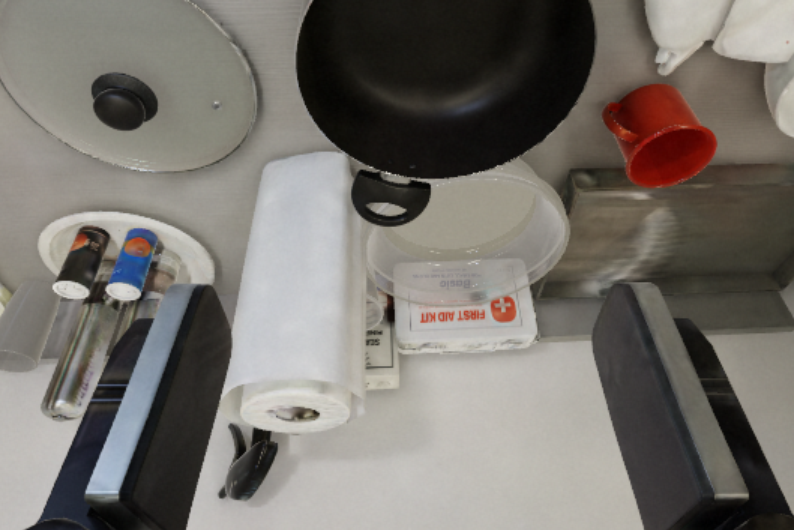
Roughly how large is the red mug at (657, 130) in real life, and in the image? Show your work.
Physical size ≈ 11.4 cm
Opposite edges: (637, 88), (683, 181)
Size in the image = sqrt((683 - 637)^2 + (181 - 88)^2) = 104 px
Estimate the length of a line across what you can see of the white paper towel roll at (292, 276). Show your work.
Physical size ≈ 30.5 cm
Opposite edges: (291, 435), (294, 156)
Size in the image = sqrt((294 - 291)^2 + (435 - 156)^2) = 279 px
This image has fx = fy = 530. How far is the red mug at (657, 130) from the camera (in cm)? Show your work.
Depth = focal length * physical size / size in the image = 530 * 11.4 / 104 = 58.1 cm
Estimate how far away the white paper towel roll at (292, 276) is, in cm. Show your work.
Depth = focal length * physical size / size in the image = 530 * 30.5 / 279 = 57.9 cm
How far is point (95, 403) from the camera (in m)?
0.081
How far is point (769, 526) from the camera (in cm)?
6.4
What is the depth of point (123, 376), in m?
0.084
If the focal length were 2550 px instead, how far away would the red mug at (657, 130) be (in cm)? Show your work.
Depth = focal length * physical size / size in the image = 2550 * 11.4 / 104 = 279.5 cm
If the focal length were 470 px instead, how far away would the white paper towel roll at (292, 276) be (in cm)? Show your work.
Depth = focal length * physical size / size in the image = 470 * 30.5 / 279 = 51.4 cm
